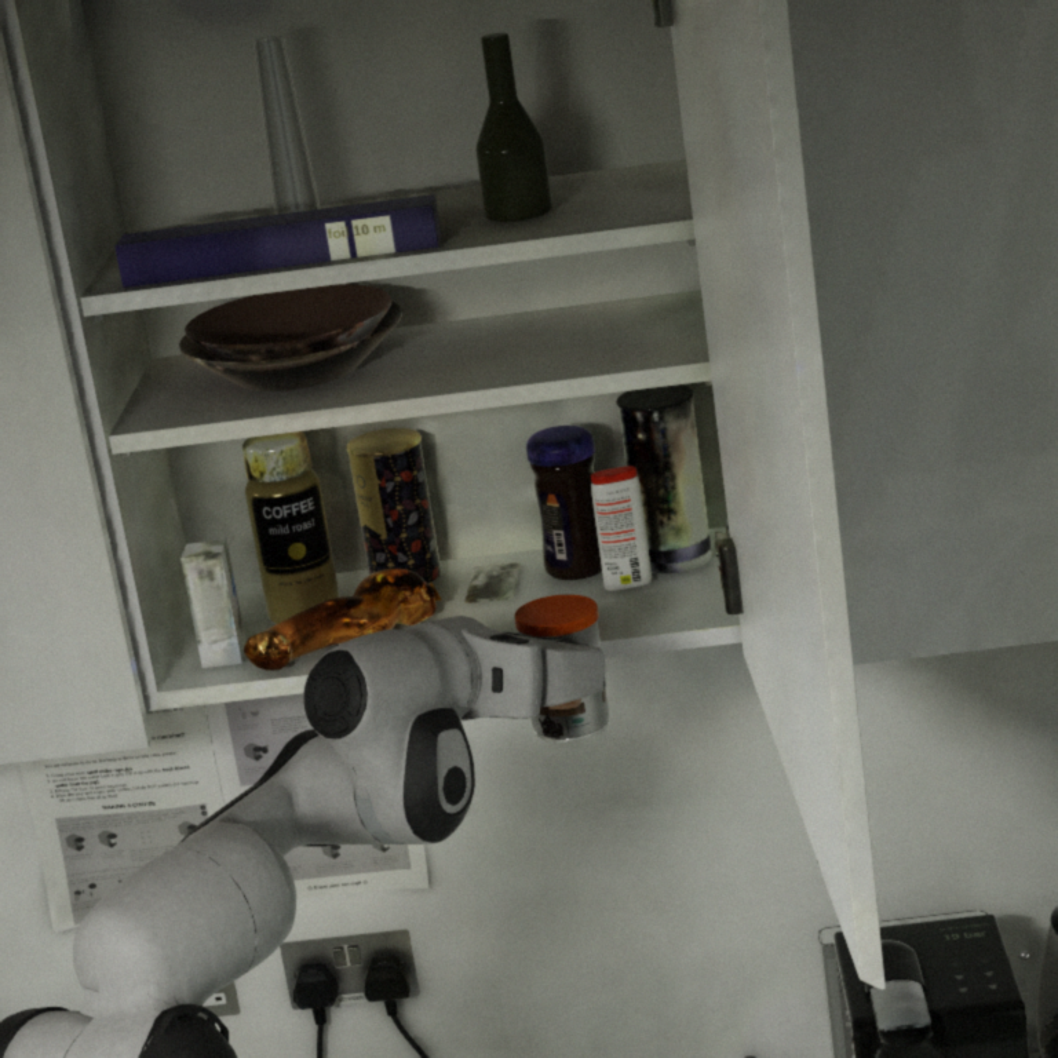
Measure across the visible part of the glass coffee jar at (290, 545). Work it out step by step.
Real span ~ 7.4 cm
Edges: (256, 552), (329, 539)
Span in the image = sqrt((329 - 256)**2 + (552 - 539)**2) = 74 px
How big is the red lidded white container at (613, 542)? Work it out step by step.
Real span ~ 12.2 cm
Edges: (612, 468), (629, 588)
Span in the image = sqrt((629 - 612)**2 + (588 - 468)**2) = 121 px
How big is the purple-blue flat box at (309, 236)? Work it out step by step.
Real span ~ 29.6 cm
Edges: (117, 261), (439, 220)
Span in the image = sqrt((439 - 117)**2 + (261 - 220)**2) = 325 px
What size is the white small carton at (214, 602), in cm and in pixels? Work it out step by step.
Real span ~ 16.0 cm
Edges: (198, 502), (224, 665)
Span in the image = sqrt((224 - 198)**2 + (665 - 502)**2) = 165 px
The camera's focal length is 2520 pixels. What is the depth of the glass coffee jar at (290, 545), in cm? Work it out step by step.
Distance = focal length * real span / span in the image = 2520 * 7.4 / 74 = 252.0 cm
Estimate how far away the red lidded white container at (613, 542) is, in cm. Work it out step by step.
Distance = focal length * real span / span in the image = 2520 * 12.2 / 121 = 254.1 cm
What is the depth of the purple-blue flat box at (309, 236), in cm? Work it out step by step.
Distance = focal length * real span / span in the image = 2520 * 29.6 / 325 = 229.5 cm
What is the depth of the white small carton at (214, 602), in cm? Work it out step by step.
Distance = focal length * real span / span in the image = 2520 * 16.0 / 165 = 244.4 cm
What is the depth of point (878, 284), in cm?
221.2
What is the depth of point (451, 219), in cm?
236.8
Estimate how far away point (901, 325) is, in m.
2.225
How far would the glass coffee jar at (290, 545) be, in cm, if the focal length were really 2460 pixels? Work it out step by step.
Distance = focal length * real span / span in the image = 2460 * 7.4 / 74 = 246.0 cm
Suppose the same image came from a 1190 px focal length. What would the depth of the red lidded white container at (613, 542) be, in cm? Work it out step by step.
Distance = focal length * real span / span in the image = 1190 * 12.2 / 121 = 120.0 cm
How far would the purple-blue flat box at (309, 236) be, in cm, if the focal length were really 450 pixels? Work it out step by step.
Distance = focal length * real span / span in the image = 450 * 29.6 / 325 = 41.0 cm
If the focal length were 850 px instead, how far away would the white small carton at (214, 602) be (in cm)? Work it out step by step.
Distance = focal length * real span / span in the image = 850 * 16.0 / 165 = 82.4 cm
